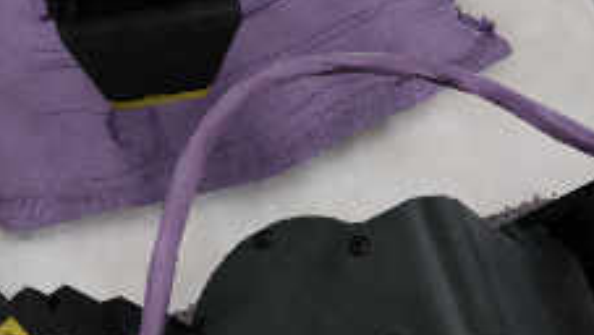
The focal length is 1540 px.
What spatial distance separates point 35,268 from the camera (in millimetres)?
611

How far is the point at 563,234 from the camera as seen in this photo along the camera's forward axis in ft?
1.372

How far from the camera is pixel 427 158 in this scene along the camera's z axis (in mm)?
619

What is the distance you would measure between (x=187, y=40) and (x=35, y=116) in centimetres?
14.9

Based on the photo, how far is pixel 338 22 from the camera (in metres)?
0.644

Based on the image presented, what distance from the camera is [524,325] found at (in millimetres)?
342

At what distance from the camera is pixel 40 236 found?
0.617m

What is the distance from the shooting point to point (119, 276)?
1.989 feet

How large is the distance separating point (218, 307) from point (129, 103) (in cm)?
18.3

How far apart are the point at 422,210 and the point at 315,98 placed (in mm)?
293

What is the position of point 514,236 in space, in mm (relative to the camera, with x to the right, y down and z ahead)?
(53, 17, 377)

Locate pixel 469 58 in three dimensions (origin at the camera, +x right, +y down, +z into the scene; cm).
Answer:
(7.0, -4.4, 63.4)

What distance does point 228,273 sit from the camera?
354 mm

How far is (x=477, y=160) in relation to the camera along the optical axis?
0.617 metres

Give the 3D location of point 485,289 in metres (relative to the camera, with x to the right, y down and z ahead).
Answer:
(0.040, 0.026, 0.331)
